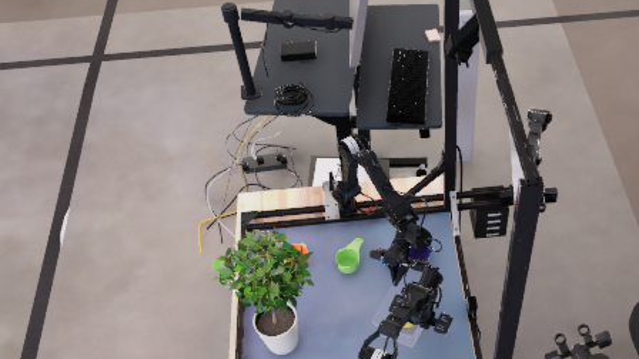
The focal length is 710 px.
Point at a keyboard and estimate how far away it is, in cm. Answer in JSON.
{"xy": [404, 87], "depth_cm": 281.8}
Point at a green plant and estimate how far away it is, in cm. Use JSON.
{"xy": [270, 316], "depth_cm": 216.3}
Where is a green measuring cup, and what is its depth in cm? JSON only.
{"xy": [348, 265], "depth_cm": 241.4}
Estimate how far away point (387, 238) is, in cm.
248.2
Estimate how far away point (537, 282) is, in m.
3.382
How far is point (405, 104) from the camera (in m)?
2.773
